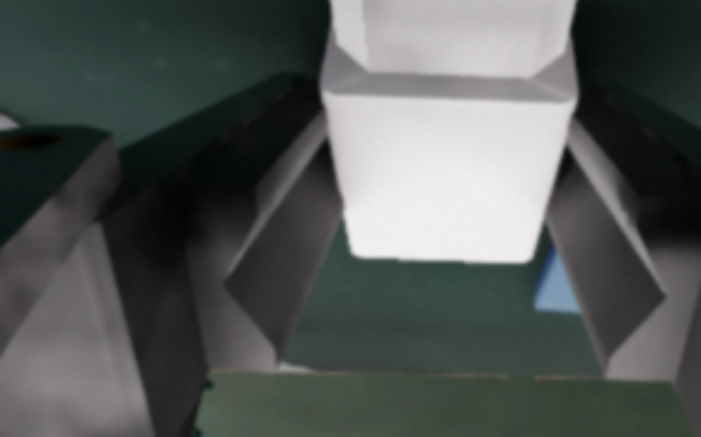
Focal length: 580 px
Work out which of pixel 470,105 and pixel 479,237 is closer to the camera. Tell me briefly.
Pixel 470,105, by the look of it.

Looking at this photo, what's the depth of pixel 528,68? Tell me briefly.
Maybe 8.2 centimeters.

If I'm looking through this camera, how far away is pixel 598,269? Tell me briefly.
Approximately 6.9 centimeters.

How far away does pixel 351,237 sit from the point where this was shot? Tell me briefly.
Around 11.3 centimeters.

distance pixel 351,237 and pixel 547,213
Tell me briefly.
Looks like 3.8 centimeters.

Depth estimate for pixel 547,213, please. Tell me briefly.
I'd say 9.7 centimeters.

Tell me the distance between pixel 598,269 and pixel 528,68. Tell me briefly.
Around 3.1 centimeters.

